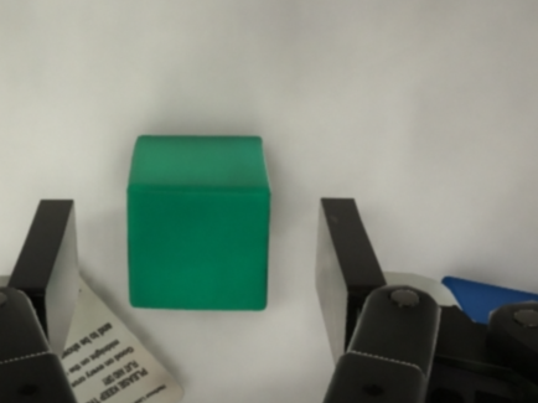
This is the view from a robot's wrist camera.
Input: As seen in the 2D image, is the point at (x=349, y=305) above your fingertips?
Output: No
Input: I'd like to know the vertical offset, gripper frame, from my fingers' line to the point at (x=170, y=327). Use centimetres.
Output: 3.8 centimeters down
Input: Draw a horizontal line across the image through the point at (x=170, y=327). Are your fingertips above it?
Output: Yes
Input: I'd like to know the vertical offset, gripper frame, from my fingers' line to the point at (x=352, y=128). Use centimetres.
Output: 1.6 centimeters up
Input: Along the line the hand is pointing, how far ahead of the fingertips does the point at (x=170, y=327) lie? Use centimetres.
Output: 2.3 centimeters
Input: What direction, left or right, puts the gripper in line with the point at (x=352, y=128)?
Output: Right
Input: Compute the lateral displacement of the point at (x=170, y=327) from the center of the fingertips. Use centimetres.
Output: 0.7 centimeters left
